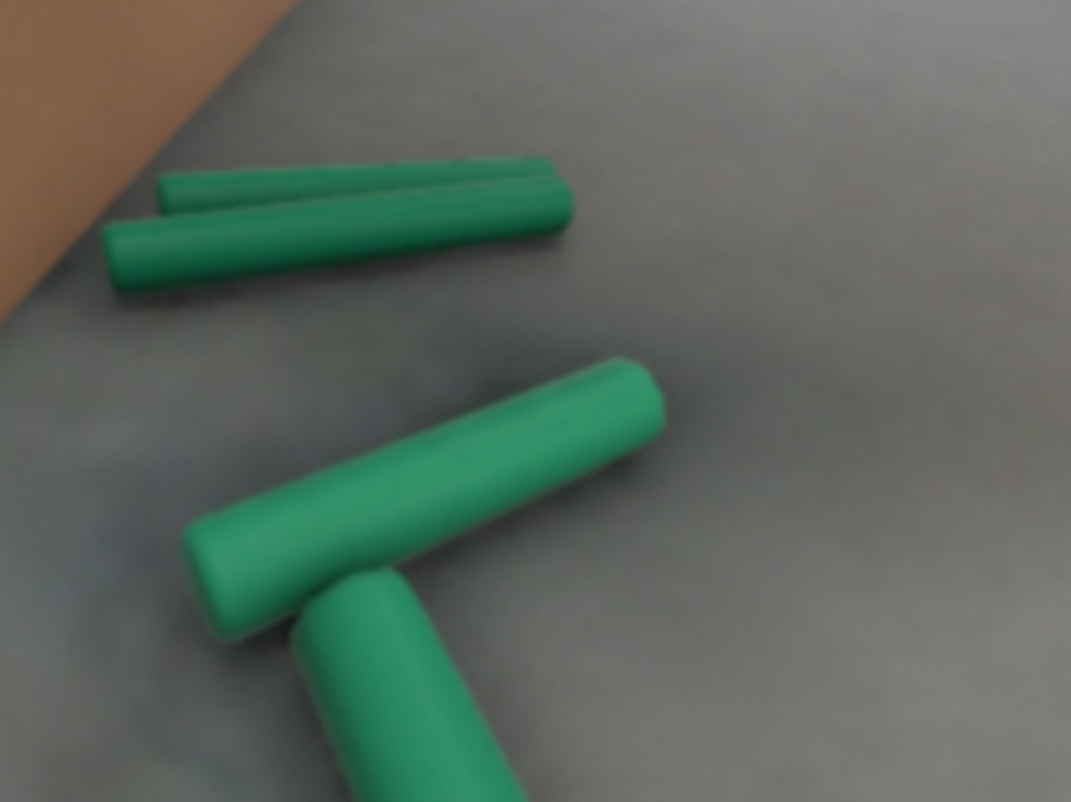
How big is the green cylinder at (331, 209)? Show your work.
Actual span ≈ 7.3 cm
Edge pixels: (101, 244), (556, 176)
Apparent span = √((556 - 101)² + (244 - 176)²) = 460 px
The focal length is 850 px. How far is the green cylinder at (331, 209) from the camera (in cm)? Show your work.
Distance from the camera = focal length × actual span / apparent span = 850 × 7.3 / 460 = 13.5 cm
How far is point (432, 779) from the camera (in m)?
0.069
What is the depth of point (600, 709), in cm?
9.0
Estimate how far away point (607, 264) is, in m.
0.156
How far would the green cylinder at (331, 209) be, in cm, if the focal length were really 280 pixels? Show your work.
Distance from the camera = focal length × actual span / apparent span = 280 × 7.3 / 460 = 4.4 cm
